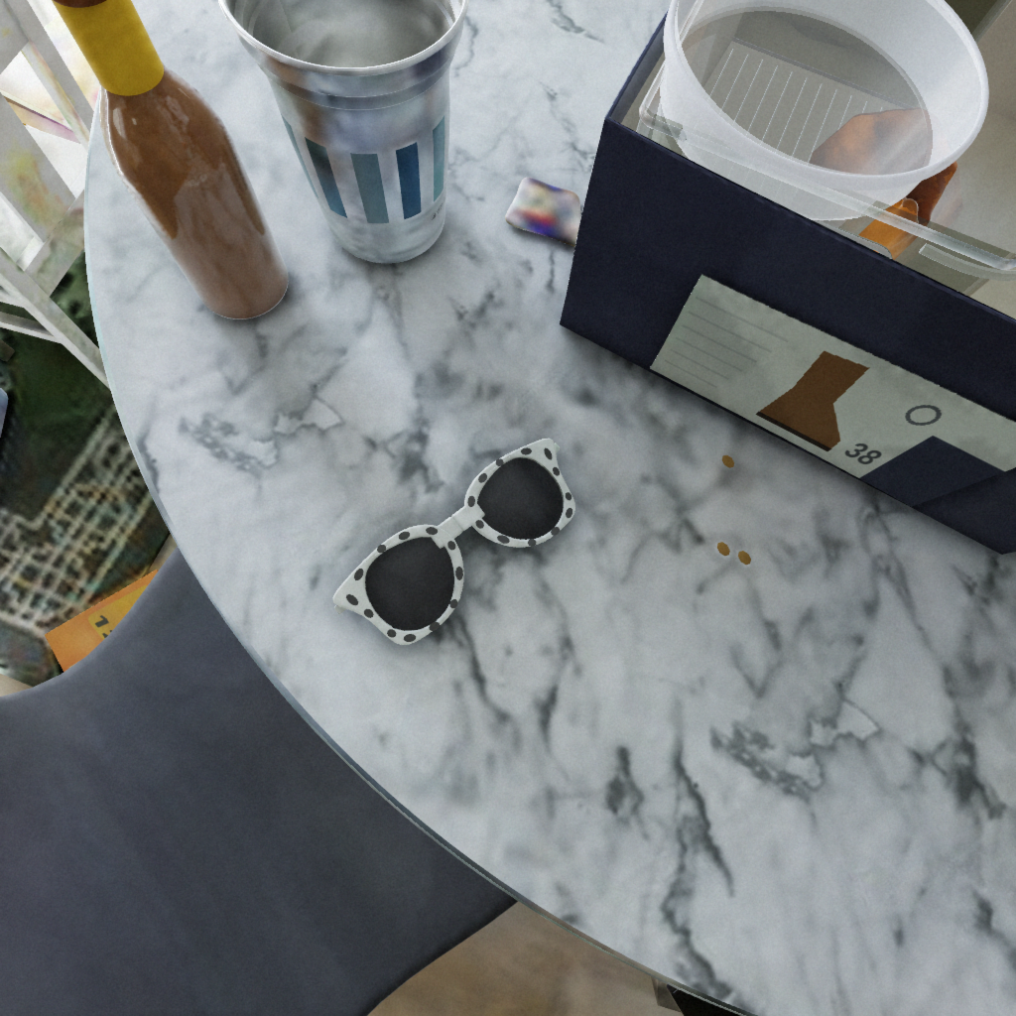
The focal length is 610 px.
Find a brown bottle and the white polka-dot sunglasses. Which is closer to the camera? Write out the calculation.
Brown bottle: pixel (152, 114), depth ~ 22.8 cm
White polka-dot sunglasses: pixel (413, 589), depth ~ 27.0 cm
Depths: 22.8 < 27.0
Closer to the camera: brown bottle
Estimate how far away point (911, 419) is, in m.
0.263
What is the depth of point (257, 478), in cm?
30.6
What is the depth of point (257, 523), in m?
0.299
